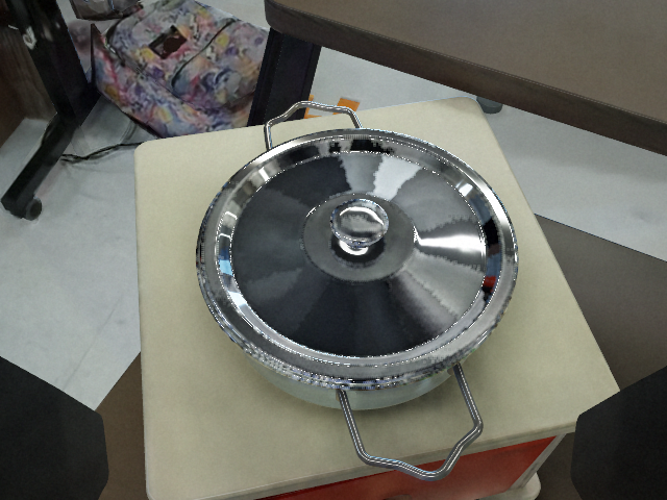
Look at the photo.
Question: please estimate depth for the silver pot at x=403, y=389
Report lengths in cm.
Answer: The estimated depth of the silver pot at x=403, y=389 from the camera is 18.6 centimetres.

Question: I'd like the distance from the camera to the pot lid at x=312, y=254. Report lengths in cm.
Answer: The picture puts the pot lid at x=312, y=254 at a depth of 19.5 centimetres.

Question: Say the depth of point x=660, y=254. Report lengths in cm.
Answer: The picture puts point x=660, y=254 at a depth of 124.9 centimetres.

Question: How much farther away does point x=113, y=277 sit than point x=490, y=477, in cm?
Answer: Depth-wise, point x=113, y=277 exceeds point x=490, y=477 by 98.3 centimetres.

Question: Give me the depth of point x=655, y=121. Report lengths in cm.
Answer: The estimated depth of point x=655, y=121 from the camera is 25.1 centimetres.

